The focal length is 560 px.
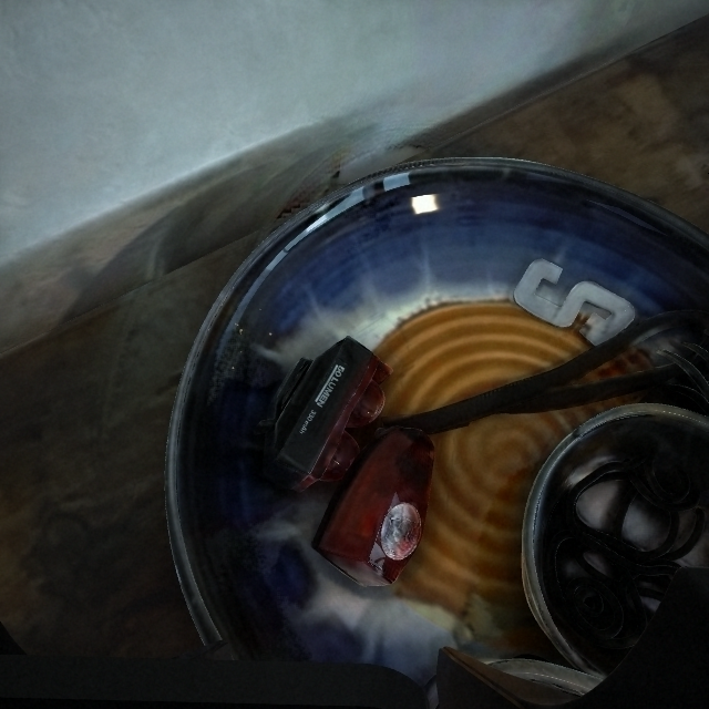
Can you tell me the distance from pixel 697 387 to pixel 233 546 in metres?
0.21

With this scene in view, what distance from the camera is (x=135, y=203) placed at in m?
0.27

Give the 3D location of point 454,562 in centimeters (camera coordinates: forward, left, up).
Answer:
(22.8, -4.1, -8.5)

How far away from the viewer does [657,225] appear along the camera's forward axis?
0.909 feet

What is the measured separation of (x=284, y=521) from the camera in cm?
22.7

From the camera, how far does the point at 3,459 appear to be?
0.25 m

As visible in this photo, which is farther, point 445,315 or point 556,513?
point 445,315

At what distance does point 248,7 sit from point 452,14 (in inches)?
4.83

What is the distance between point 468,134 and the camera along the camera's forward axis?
0.36 m

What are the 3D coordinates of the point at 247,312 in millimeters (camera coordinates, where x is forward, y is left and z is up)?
(249, 48, 19)

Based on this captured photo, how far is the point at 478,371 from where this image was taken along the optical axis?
266 millimetres

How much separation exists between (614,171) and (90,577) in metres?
0.36

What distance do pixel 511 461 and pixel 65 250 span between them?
227mm

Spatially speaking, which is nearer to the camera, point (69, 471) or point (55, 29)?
point (55, 29)

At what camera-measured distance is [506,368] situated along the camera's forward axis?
268 millimetres

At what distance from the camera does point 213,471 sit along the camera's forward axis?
0.22 metres

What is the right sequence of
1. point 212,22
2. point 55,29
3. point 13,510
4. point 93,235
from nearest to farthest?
point 55,29 → point 212,22 → point 13,510 → point 93,235
